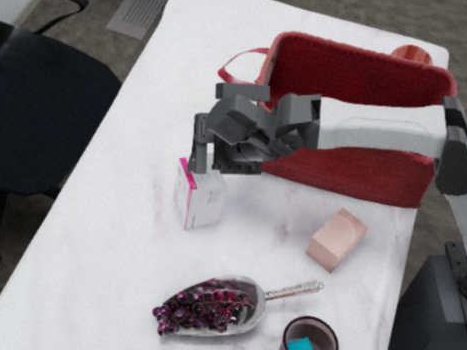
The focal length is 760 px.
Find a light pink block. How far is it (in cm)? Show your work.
Pixel: (328, 248)
Endpoints: (315, 261), (357, 218)
Size in the image = sqrt((357 - 315)^2 + (261 - 218)^2) = 60 px
Real size: about 11.2 cm
Depth = focal length * real size / size in the image = 760 * 11.2 / 60 = 141.9 cm
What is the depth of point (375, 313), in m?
1.350
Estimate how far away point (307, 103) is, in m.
1.140
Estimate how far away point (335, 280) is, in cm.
138.3
